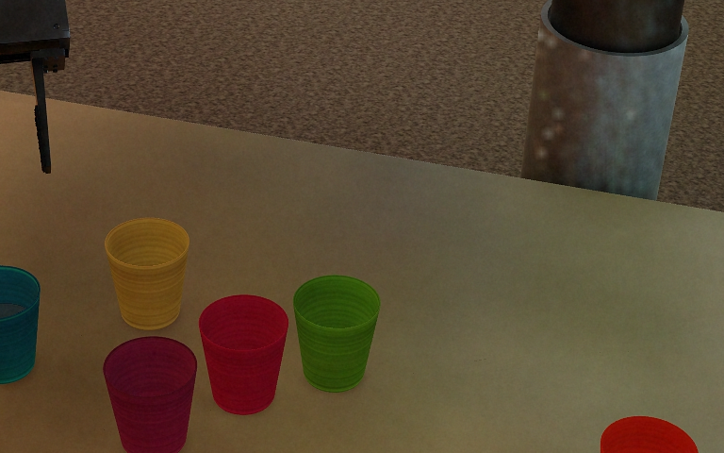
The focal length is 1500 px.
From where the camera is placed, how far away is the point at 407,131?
3094 millimetres

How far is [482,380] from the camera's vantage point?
1345 mm

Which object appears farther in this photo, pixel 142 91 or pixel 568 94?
pixel 142 91

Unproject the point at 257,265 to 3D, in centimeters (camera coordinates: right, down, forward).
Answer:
(-10.2, 3.8, 147.0)

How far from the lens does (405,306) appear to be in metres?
1.43

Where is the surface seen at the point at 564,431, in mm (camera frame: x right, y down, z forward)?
(174, 177, 1295)

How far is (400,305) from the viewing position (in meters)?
1.43

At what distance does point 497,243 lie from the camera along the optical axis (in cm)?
151.8

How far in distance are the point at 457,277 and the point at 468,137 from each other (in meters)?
1.64

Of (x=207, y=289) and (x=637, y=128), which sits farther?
(x=637, y=128)

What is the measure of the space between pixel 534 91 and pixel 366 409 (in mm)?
504

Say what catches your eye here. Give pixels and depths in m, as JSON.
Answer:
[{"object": "yellow plastic cup", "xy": [150, 250], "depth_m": 1.400}, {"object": "purple plastic cup", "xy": [157, 410], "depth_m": 1.198}, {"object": "pink plastic cup", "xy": [247, 337], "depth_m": 1.317}, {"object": "green plastic cup", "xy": [347, 333], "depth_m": 1.271}]

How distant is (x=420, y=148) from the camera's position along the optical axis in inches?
119.80

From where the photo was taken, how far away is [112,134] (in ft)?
5.42

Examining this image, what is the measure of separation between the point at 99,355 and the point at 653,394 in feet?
1.63

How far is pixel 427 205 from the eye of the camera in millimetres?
1568

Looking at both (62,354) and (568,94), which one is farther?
(568,94)

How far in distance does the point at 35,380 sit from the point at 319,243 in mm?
328
